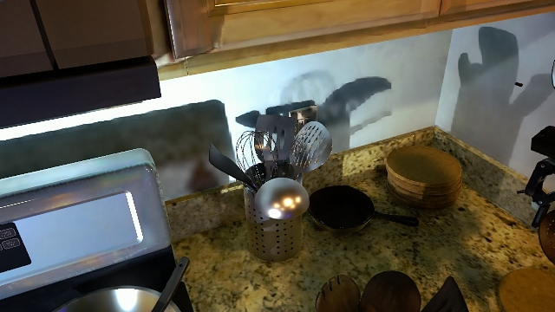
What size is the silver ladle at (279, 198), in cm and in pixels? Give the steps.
Physical size ≈ 8.9 cm
Endpoints: (254, 198), (308, 198)
Size in pixels = 308 - 254 = 54 px
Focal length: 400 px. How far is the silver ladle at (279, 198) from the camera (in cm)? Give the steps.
Distance from the camera = focal length × physical size / size in pixels = 400 × 8.9 / 54 = 65.9 cm
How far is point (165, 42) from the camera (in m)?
0.42
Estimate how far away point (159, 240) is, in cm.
70.6
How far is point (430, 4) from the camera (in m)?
0.51
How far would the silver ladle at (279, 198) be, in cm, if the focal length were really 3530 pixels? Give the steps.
Distance from the camera = focal length × physical size / size in pixels = 3530 × 8.9 / 54 = 581.8 cm
